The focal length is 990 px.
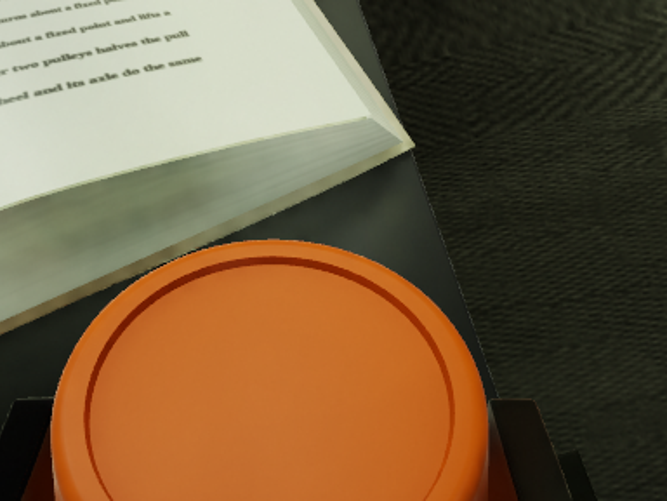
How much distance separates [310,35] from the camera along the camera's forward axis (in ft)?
1.053

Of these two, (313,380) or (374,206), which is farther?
(374,206)

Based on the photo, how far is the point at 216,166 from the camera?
0.287 metres

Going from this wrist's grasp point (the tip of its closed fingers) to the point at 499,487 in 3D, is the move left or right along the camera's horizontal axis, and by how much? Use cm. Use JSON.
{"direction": "right", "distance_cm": 3.3}

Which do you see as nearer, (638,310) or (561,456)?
(561,456)

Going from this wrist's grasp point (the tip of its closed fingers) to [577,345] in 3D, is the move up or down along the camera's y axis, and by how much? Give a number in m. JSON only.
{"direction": "down", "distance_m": 0.076}

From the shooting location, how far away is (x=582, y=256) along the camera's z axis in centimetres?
114.8

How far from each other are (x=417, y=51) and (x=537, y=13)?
17.4 cm

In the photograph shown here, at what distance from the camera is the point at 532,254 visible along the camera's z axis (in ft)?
3.763

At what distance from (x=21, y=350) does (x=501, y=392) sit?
2.718ft

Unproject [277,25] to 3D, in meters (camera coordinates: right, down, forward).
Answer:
(-0.018, -0.072, 0.318)

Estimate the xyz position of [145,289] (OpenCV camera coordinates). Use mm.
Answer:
(-26, 5, 135)

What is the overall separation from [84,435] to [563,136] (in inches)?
45.72

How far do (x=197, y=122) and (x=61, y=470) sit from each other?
0.178 m

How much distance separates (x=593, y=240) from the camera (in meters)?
1.158

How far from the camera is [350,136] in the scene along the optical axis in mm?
312

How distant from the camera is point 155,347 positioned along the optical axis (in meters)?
0.130

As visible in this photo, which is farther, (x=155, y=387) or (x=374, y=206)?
(x=374, y=206)

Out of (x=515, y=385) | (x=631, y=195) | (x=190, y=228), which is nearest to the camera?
(x=190, y=228)

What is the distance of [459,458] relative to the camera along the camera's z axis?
0.119 m

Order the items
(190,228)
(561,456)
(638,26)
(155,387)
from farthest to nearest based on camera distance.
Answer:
1. (638,26)
2. (561,456)
3. (190,228)
4. (155,387)

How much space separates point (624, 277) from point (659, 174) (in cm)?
15.1

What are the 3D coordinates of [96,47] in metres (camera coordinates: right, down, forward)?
(-0.069, -0.059, 0.288)

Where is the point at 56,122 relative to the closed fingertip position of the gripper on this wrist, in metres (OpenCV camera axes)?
(-0.067, -0.063, 0.108)

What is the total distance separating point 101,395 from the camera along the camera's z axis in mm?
125

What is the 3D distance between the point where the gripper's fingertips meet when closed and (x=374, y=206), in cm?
16.6

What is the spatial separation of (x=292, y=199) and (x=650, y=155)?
98.7 centimetres
